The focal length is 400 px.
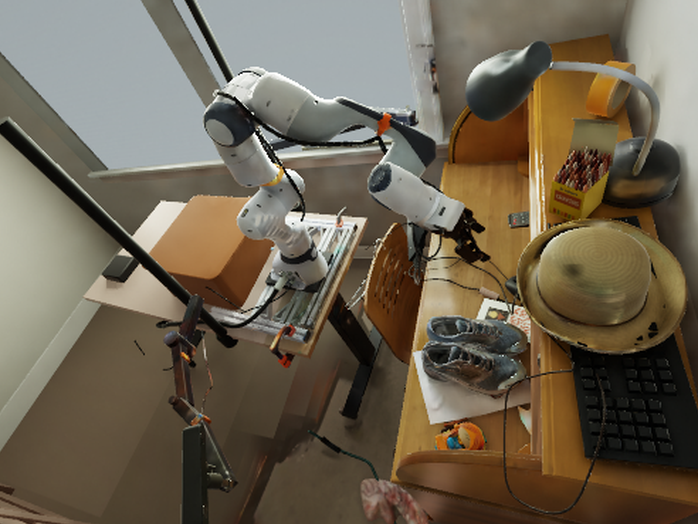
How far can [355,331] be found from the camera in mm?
1736

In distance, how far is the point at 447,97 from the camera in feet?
4.981

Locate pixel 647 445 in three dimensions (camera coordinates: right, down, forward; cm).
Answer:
(39.9, 24.4, 53.4)

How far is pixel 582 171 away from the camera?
76.3 centimetres

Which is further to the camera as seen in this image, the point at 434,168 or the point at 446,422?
the point at 434,168

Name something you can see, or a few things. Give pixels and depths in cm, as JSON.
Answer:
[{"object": "straw hat", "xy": [602, 287], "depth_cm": 58.0}, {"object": "sneaker", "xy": [480, 367], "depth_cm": 102.4}, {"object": "white paper", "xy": [447, 401], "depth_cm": 107.8}, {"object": "desk lamp", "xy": [644, 175], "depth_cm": 75.3}, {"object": "crayon box", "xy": [586, 149], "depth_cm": 76.7}]

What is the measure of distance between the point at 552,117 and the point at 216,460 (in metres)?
1.124

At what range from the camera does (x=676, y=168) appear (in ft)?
2.472

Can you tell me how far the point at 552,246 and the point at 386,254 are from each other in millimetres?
860

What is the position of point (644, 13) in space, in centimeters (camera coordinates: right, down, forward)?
(72.8, -61.1, 99.5)

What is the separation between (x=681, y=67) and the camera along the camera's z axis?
0.768 metres

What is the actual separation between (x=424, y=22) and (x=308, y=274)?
91.0 cm

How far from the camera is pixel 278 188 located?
3.759 feet

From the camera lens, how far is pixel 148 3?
148.9 centimetres

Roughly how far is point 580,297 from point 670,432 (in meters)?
0.205

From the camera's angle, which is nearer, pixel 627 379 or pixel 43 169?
pixel 627 379

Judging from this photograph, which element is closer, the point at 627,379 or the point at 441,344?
the point at 627,379

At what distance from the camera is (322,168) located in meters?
1.963
